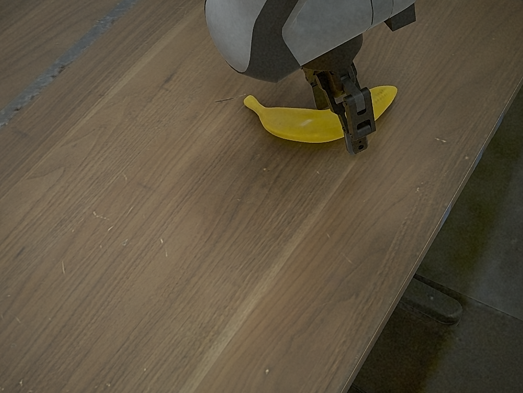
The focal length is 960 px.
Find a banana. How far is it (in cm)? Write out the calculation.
Pixel: (326, 122)
Edge pixels: (290, 140), (295, 107)
Size in the image = √((295 - 290)² + (140 - 107)²) = 33 px
True size ≈ 3.5 cm
Depth = focal length × true size / size in the image = 960 × 3.5 / 33 = 101.8 cm
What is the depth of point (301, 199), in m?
0.979
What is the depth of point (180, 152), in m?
1.019
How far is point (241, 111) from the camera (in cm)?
107.0
